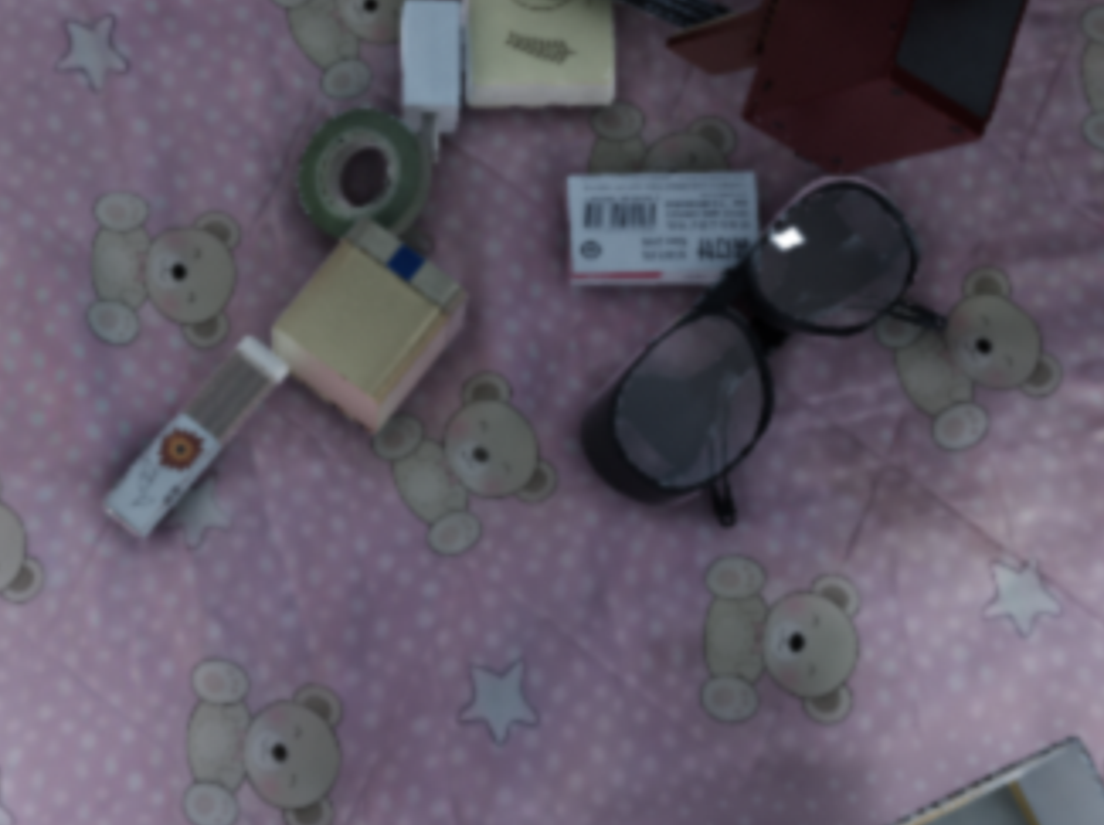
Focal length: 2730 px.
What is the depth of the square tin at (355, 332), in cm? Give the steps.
Real span ~ 5.3 cm
Endpoints: (301, 292), (418, 379)
Apparent span = sqrt((418 - 301)**2 + (379 - 292)**2) = 146 px
Depth = focal length * real span / apparent span = 2730 * 5.3 / 146 = 99.1 cm
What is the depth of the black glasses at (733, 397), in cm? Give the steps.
Real span ~ 14.5 cm
Endpoints: (630, 499), (909, 225)
Apparent span = sqrt((909 - 630)**2 + (499 - 225)**2) = 391 px
Depth = focal length * real span / apparent span = 2730 * 14.5 / 391 = 101.2 cm
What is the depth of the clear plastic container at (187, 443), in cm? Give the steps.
Real span ~ 7.6 cm
Endpoints: (120, 522), (258, 363)
Apparent span = sqrt((258 - 120)**2 + (522 - 363)**2) = 211 px
Depth = focal length * real span / apparent span = 2730 * 7.6 / 211 = 98.3 cm
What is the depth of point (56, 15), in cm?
102.8
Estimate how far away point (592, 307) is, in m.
0.999
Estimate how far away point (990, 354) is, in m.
0.991
